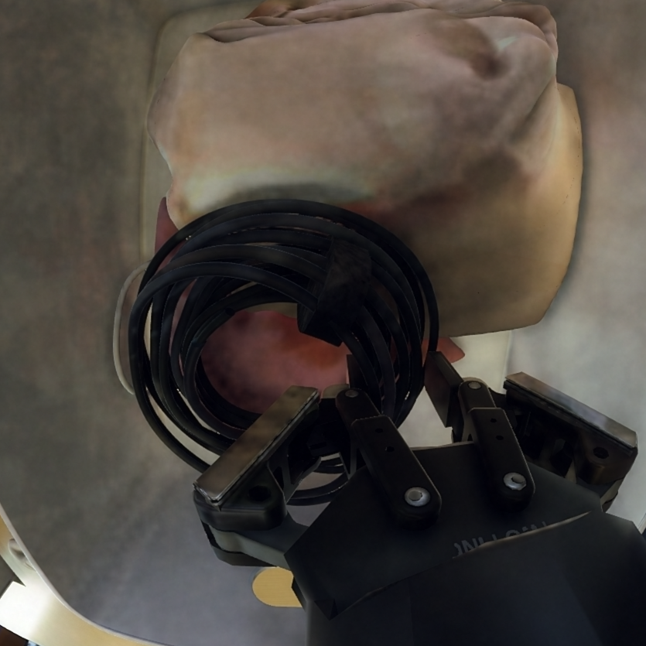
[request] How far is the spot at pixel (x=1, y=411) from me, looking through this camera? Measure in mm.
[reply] Maybe 93 millimetres.
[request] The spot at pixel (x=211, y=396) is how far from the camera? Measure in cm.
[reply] The spot at pixel (x=211, y=396) sits about 18.3 centimetres away.
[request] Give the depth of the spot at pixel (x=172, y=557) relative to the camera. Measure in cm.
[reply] I'd estimate 16.1 centimetres.
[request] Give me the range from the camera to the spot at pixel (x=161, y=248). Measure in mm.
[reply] It's 139 millimetres away.
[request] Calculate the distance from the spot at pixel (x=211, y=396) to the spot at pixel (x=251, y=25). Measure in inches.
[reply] approx 7.5 inches
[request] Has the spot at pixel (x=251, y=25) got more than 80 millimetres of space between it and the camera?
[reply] Yes.
